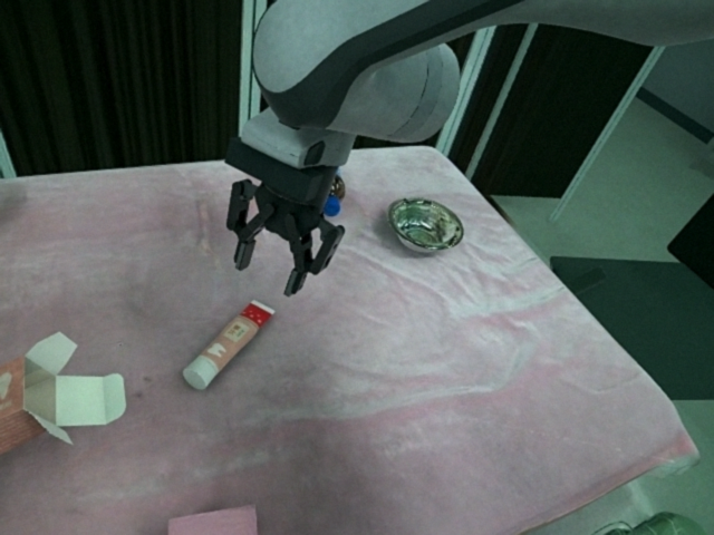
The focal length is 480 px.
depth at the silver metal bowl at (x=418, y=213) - 84.4cm.
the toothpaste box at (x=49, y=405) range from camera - 37.1cm.
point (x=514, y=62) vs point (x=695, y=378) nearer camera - Point (x=695, y=378).
